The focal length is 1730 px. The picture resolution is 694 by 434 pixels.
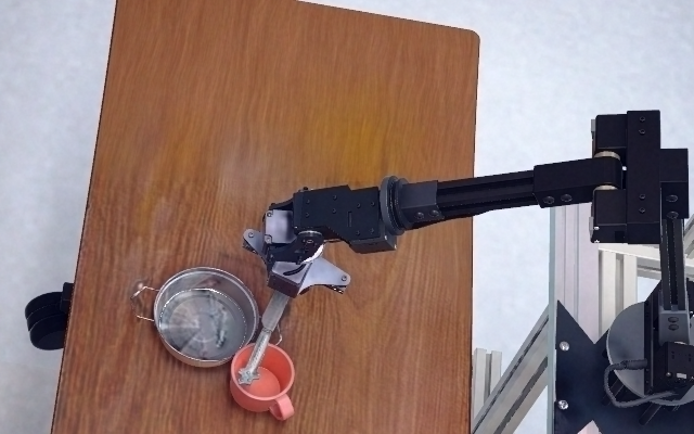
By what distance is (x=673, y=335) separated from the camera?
153.1cm

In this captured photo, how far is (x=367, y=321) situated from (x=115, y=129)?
0.323m

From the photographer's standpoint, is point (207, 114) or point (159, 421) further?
point (207, 114)

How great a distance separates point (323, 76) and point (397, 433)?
1.351 feet

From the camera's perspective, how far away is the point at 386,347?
1.692 metres

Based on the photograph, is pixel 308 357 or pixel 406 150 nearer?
pixel 308 357

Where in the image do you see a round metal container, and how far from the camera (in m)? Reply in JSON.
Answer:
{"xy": [210, 324], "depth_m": 1.664}

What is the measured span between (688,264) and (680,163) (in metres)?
0.458

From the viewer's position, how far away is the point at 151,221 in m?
1.711

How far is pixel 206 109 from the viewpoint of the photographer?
5.879 ft

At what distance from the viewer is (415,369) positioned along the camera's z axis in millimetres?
1687

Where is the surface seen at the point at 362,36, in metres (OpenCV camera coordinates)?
(0.017, -0.196, 1.881)

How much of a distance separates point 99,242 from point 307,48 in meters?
0.333

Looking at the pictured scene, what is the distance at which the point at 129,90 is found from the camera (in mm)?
1785

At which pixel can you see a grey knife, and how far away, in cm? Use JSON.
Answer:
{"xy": [247, 374], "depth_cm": 154.9}

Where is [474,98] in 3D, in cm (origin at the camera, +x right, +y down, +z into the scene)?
(13.7, -12.8, 186.8)

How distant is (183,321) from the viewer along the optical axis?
1.660 m

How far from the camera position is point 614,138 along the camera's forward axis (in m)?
1.353

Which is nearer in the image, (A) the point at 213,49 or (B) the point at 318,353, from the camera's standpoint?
(B) the point at 318,353
